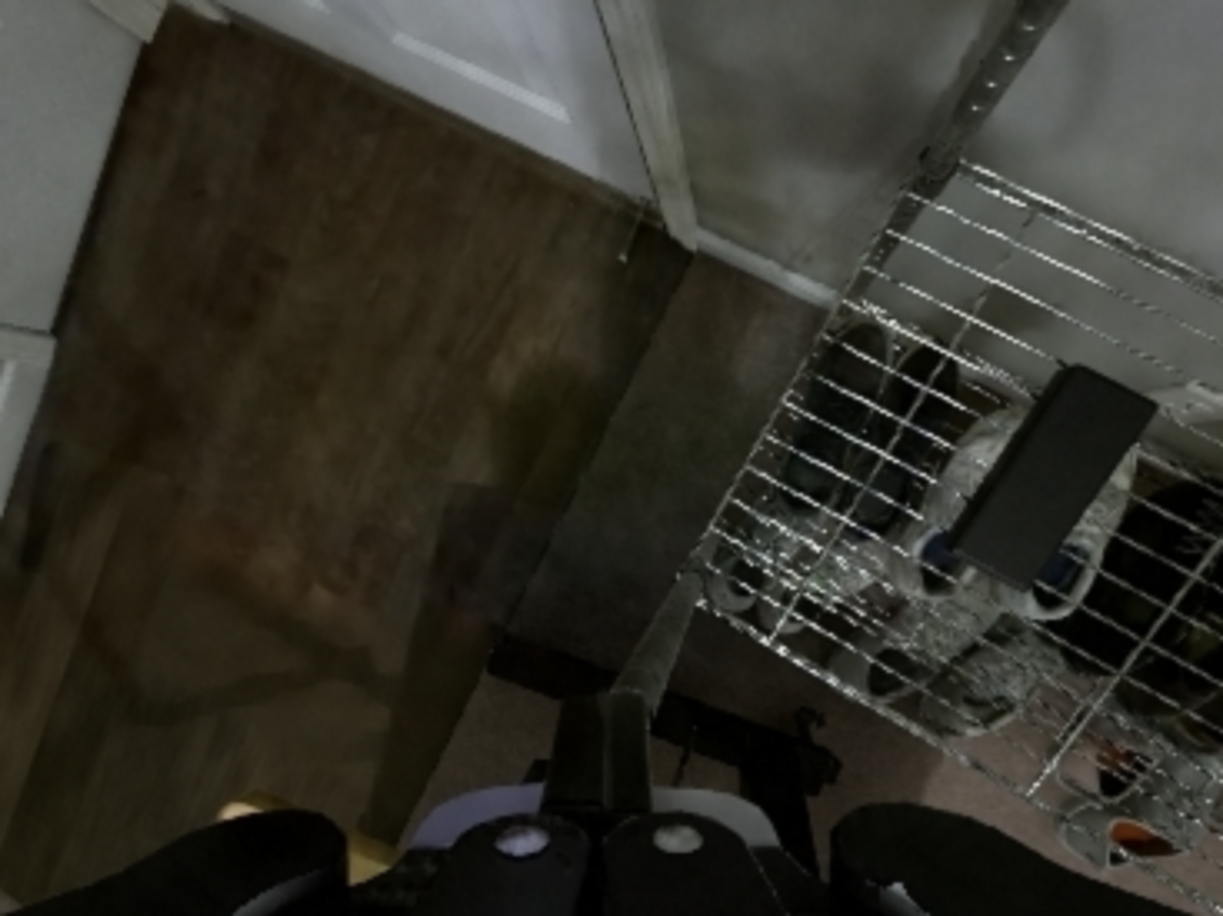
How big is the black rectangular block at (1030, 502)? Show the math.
Physical size ≈ 15.9 cm
Edges: (984, 572), (1113, 380)
Size in pixels = √((1113 − 984)² + (572 − 380)²) = 231 px
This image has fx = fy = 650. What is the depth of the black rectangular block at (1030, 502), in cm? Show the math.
Depth = focal length × physical size / size in pixels = 650 × 15.9 / 231 = 44.7 cm
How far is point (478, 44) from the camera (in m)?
0.798
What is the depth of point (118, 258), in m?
1.324
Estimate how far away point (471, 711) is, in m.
1.262
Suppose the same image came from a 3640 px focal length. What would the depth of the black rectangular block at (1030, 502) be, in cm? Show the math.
Depth = focal length × physical size / size in pixels = 3640 × 15.9 / 231 = 250.5 cm
